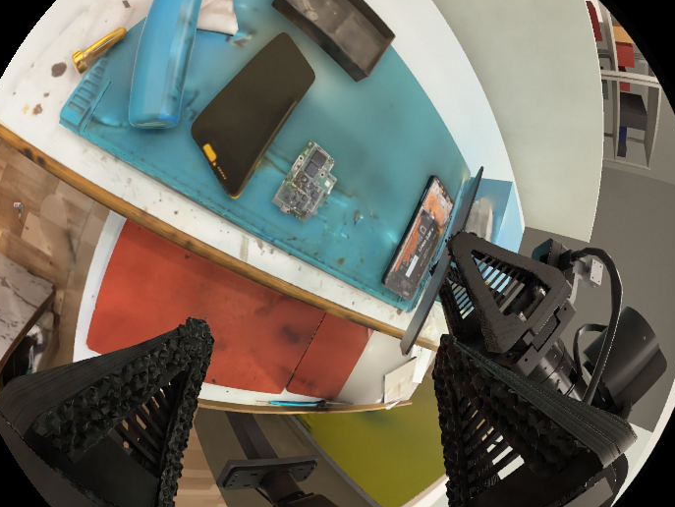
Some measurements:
Q: Give me the depth of the dark tray at 315,8. Use a full sentence.
A: The range from the camera to the dark tray at 315,8 is 0.17 meters.
Q: Please determine how far apart the blue cylinder at 173,59 and the black phone screen at 276,84 are. Use a full sentence.
A: Taking depth into account, the blue cylinder at 173,59 and the black phone screen at 276,84 are 0.09 meters apart.
Q: Assess if the spot at 494,33 is at a larger distance from the camera than the black phone screen at 276,84. Yes or no?
A: Yes.
